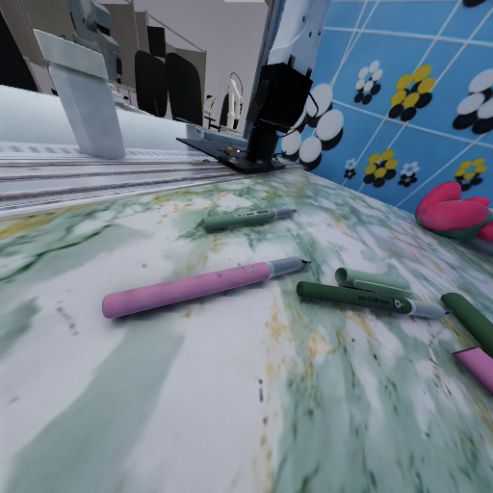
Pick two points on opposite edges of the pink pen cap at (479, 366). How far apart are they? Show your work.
Actual size ~ 1.4 cm
Endpoints: (471, 375), (490, 357)
Size in the image = sqrt((490 - 471)**2 + (375 - 357)**2) = 26 px
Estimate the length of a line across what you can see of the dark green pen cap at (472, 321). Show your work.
Actual size ~ 1.5 cm
Endpoints: (465, 328), (481, 314)
Size in the image = sqrt((481 - 465)**2 + (328 - 314)**2) = 21 px
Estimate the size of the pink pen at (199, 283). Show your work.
Actual size ~ 10.6 cm
Endpoints: (102, 308), (300, 258)
Size in the image = sqrt((300 - 102)**2 + (308 - 258)**2) = 204 px
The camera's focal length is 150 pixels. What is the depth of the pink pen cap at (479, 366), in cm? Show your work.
Depth = focal length * actual size / size in the image = 150 * 1.4 / 26 = 8.1 cm
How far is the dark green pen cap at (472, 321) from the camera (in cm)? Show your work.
Depth = focal length * actual size / size in the image = 150 * 1.5 / 21 = 10.7 cm
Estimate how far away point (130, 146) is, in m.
0.229
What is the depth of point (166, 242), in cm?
10.3
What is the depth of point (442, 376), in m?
0.080
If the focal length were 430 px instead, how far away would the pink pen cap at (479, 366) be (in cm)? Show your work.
Depth = focal length * actual size / size in the image = 430 * 1.4 / 26 = 23.2 cm
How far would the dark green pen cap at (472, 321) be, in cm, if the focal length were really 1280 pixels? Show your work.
Depth = focal length * actual size / size in the image = 1280 * 1.5 / 21 = 91.4 cm
